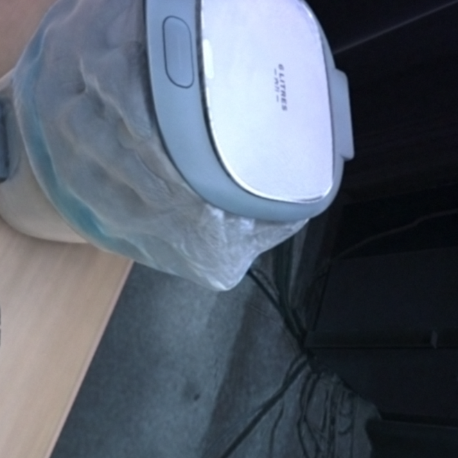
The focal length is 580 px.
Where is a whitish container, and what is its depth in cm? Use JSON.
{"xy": [208, 247], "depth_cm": 41.4}
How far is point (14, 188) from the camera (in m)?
0.47
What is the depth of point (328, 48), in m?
0.48
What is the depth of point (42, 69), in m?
0.41
